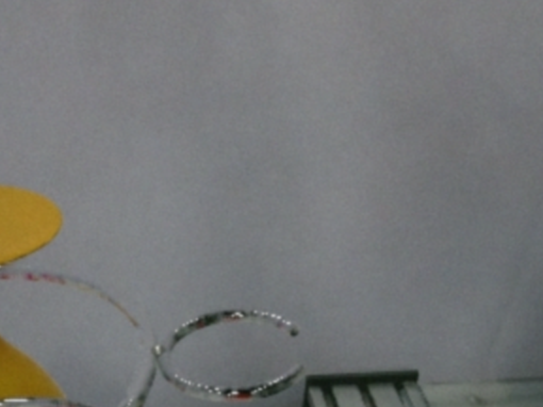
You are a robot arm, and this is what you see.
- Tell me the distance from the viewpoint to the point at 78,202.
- 53.4 centimeters
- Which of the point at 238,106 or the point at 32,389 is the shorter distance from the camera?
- the point at 32,389
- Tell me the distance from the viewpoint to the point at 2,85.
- 49.1 centimeters
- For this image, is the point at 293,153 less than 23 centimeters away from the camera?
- no
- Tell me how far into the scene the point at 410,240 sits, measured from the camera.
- 59.6 centimeters
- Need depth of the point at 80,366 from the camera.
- 59.5 centimeters
